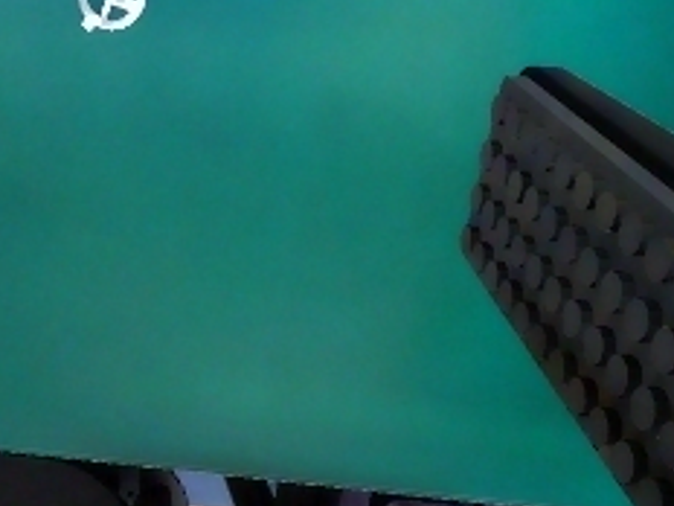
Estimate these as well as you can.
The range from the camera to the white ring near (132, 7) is 229 mm.
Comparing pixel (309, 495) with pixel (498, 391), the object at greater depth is pixel (309, 495).
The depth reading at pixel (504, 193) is 100 mm.
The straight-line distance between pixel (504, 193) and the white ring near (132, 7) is 155 mm.
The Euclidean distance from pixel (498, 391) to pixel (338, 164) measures 81 mm.
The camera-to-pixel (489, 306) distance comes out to 275 mm.
